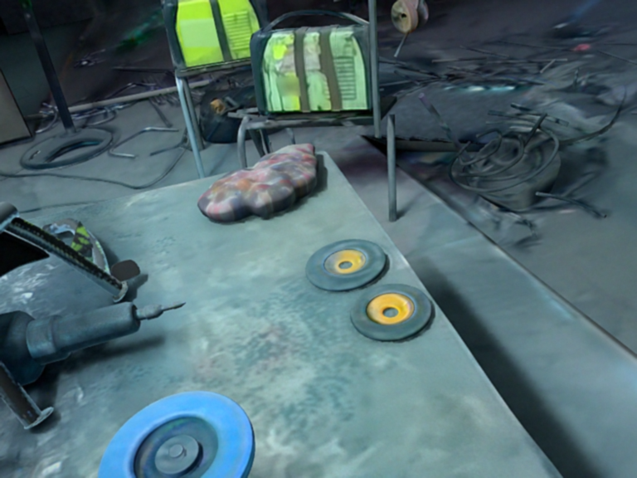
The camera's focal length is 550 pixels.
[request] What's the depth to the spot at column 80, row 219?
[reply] about 0.863m
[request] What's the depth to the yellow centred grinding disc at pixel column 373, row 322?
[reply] about 0.547m
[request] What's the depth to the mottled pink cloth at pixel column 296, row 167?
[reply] about 0.812m
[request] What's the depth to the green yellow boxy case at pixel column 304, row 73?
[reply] about 1.318m
